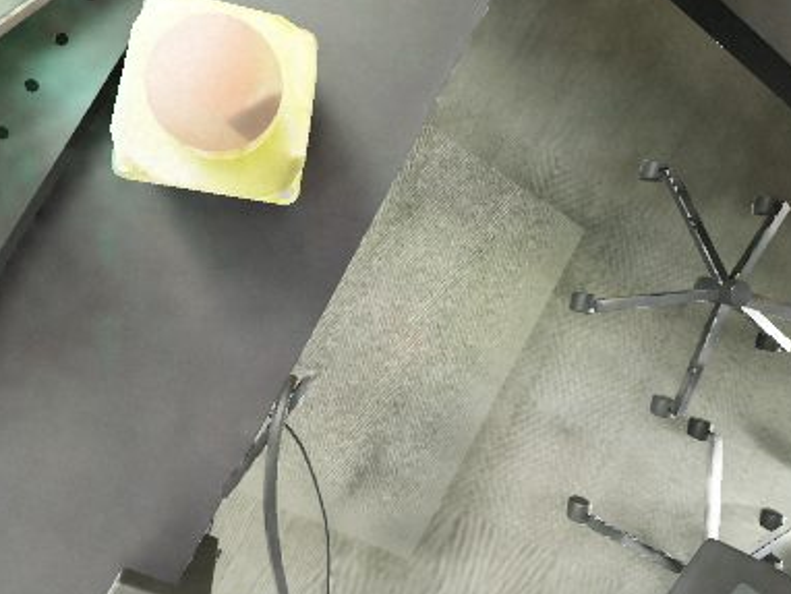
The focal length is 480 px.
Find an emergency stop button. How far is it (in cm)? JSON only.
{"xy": [214, 90], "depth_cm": 15.0}
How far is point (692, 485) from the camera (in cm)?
132.2
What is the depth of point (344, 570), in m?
1.091
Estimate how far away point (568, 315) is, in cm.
119.6
